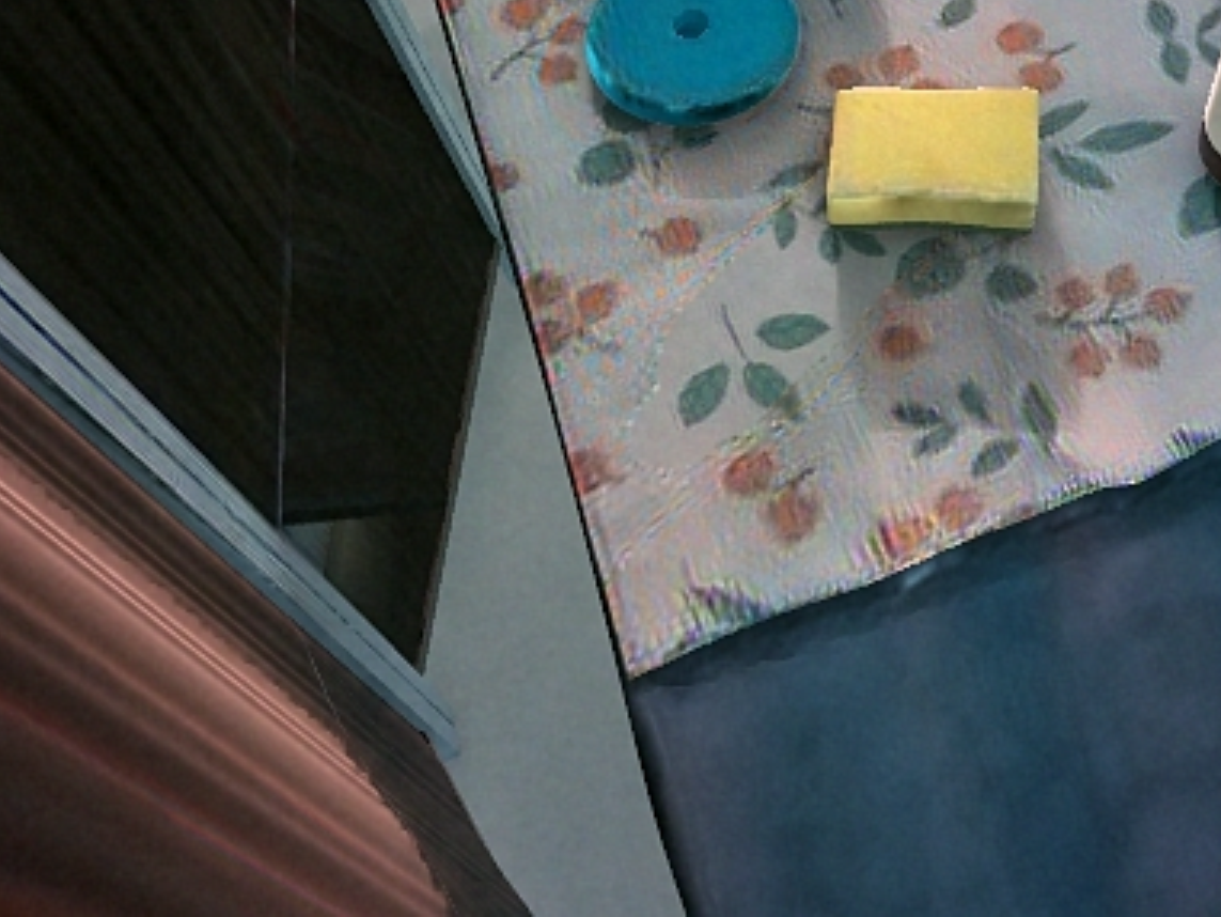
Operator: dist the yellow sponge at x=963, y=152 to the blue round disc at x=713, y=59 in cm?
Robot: 14.9
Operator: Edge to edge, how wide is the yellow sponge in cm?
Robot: 7.1
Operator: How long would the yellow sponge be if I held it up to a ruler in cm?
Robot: 10.0
